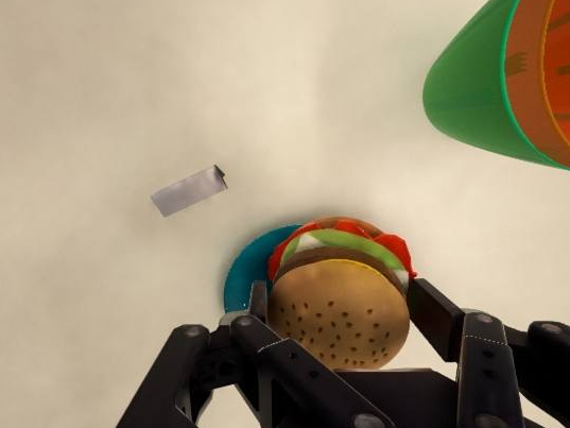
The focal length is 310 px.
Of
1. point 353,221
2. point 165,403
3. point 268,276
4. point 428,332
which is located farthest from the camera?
point 268,276

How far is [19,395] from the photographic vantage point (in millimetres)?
213

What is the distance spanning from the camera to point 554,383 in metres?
0.11

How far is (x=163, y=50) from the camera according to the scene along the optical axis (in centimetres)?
17.2

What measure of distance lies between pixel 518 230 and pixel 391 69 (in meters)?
0.12

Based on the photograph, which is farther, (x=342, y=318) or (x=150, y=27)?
(x=150, y=27)

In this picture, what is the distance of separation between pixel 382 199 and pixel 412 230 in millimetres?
28

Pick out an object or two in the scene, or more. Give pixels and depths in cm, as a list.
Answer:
- green cup (463, 103): 12.8 cm

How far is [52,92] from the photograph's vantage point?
0.17 meters

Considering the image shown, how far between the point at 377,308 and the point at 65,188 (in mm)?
190

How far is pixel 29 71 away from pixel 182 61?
0.288 ft

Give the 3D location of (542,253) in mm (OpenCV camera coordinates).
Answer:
(159, 25, 207)

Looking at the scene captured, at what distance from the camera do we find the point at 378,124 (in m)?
0.19

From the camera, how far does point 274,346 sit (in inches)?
3.57

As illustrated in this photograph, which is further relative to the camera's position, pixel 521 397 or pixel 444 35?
pixel 521 397

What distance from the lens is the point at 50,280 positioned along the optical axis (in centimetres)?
19.6

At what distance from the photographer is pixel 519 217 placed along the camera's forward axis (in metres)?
0.20

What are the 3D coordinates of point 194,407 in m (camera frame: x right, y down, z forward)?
(-0.031, 0.065, 0.101)
